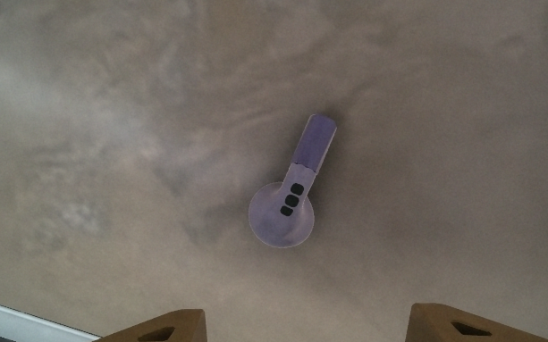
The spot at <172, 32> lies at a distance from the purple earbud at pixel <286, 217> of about 49 millimeters.
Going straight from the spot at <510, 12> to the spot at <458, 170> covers 38 millimeters.
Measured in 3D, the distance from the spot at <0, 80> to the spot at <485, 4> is 111 millimeters.
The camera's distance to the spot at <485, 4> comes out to 119 millimeters.
